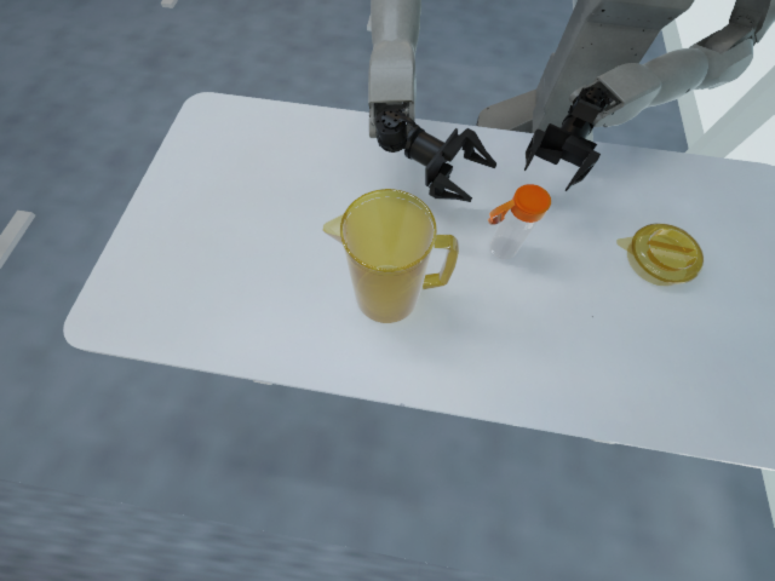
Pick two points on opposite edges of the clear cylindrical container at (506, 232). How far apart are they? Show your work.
Real span ~ 6.5 cm
Edge pixels: (497, 226), (523, 244)
Span in the image = sqrt((523 - 497)**2 + (244 - 226)**2) = 32 px
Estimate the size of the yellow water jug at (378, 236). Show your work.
Real span ~ 20.1 cm
Edge pixels: (352, 202), (421, 290)
Span in the image = sqrt((421 - 352)**2 + (290 - 202)**2) = 112 px
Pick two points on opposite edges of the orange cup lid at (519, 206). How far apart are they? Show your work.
Real span ~ 5.8 cm
Edge pixels: (518, 189), (520, 220)
Span in the image = sqrt((520 - 518)**2 + (220 - 189)**2) = 31 px
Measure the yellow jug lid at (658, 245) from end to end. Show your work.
Real span ~ 14.4 cm
Edge pixels: (649, 224), (677, 284)
Span in the image = sqrt((677 - 649)**2 + (284 - 224)**2) = 66 px
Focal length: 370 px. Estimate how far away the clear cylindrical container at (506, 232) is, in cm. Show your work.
Distance from the camera = focal length * real span / span in the image = 370 * 6.5 / 32 = 75.2 cm
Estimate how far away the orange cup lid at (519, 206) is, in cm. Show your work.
Distance from the camera = focal length * real span / span in the image = 370 * 5.8 / 31 = 69.2 cm
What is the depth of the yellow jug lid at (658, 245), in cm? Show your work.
Distance from the camera = focal length * real span / span in the image = 370 * 14.4 / 66 = 80.7 cm
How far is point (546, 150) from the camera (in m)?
0.784
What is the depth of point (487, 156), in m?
0.710
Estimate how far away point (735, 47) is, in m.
0.850
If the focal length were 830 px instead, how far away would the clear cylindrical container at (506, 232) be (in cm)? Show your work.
Distance from the camera = focal length * real span / span in the image = 830 * 6.5 / 32 = 168.6 cm
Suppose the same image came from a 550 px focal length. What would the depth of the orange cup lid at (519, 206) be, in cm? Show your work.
Distance from the camera = focal length * real span / span in the image = 550 * 5.8 / 31 = 102.9 cm
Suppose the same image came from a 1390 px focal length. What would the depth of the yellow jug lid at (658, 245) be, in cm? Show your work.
Distance from the camera = focal length * real span / span in the image = 1390 * 14.4 / 66 = 303.3 cm
